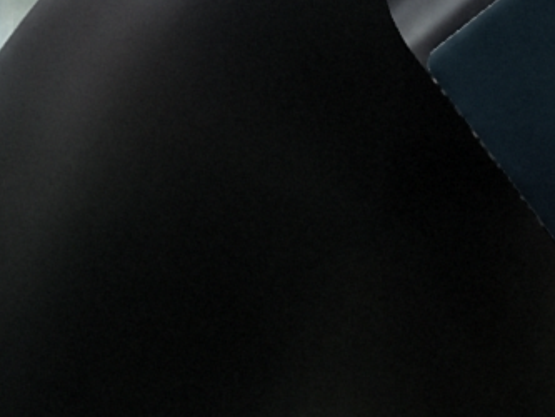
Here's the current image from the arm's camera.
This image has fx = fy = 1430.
<question>Is point <530, 115> or point <192, 29> the nearer one?</question>
<answer>point <530, 115></answer>
<question>Please report the distance between the lens and point <139, 344>. Answer in mm. Just the number.</question>
<answer>112</answer>
<question>How far does point <212, 244> sit from point <139, 344>? Answer in mm. Just the number.</question>
<answer>11</answer>
<question>Tell me the distance from the viewpoint to point <322, 352>. Answer in mm. Just the number.</question>
<answer>115</answer>
<question>distance camera point <249, 175>
Answer in mm. Just the number.</question>
<answer>121</answer>
<question>Point <180, 177> is how far from the camera? Answer in mm. Just the number.</question>
<answer>120</answer>
<question>Would you say point <212, 244> sits under 200 millimetres away from the camera?</question>
<answer>Yes</answer>
